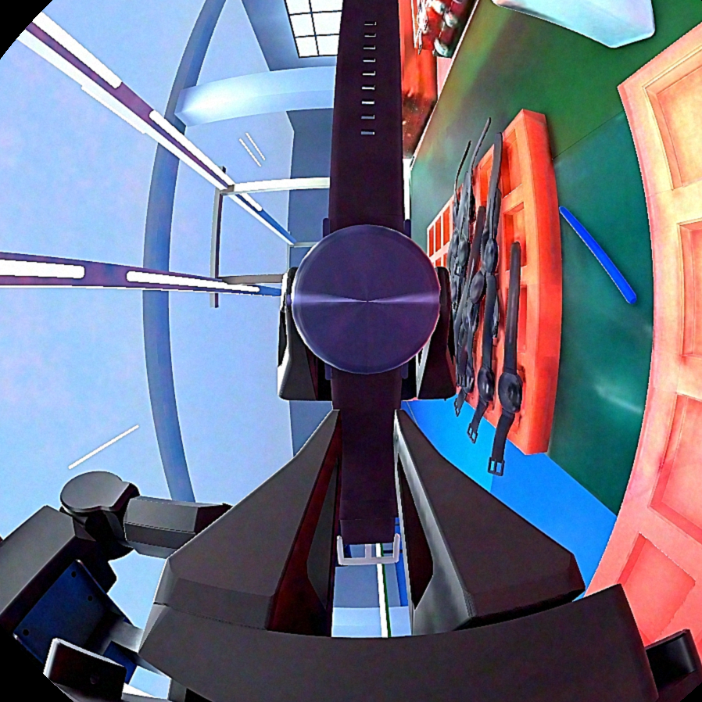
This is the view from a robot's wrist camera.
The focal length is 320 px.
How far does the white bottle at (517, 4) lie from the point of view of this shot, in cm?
11.0 cm
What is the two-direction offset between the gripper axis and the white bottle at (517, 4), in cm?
9.5 cm to the right, 20.8 cm up
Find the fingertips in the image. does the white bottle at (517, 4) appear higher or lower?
higher
